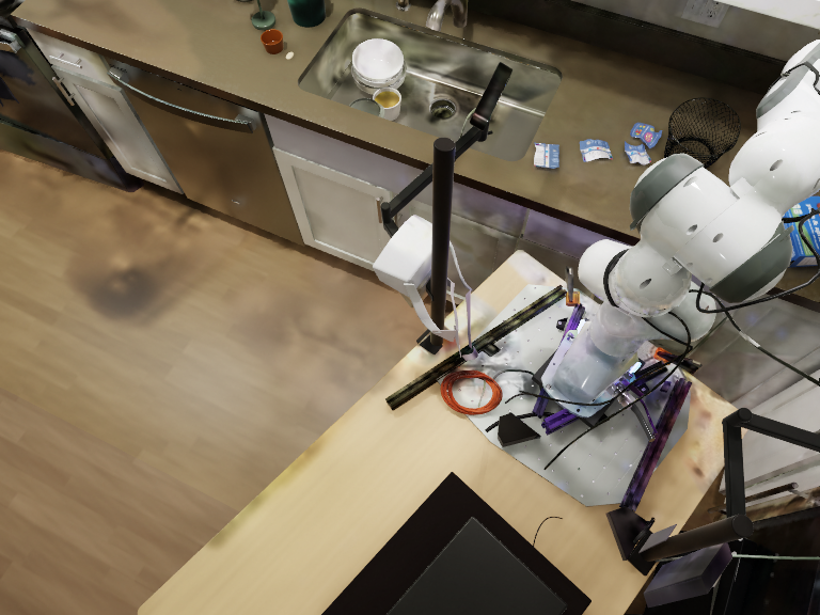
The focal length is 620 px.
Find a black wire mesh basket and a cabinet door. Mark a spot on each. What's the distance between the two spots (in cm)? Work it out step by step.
Black wire mesh basket: at (681, 139), depth ≈ 168.9 cm
Cabinet door: at (119, 90), depth ≈ 211.7 cm
Offset in the image plane ≈ 177.1 cm
Depth offset = 211.7 − 168.9 = 42.8 cm
Distance = √(offset in the image plane² + depth offset²) = √(177.1² + 42.8²) = 182.2 cm
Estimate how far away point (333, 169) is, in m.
1.939
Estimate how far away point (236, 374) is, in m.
2.398
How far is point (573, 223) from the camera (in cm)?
162.1
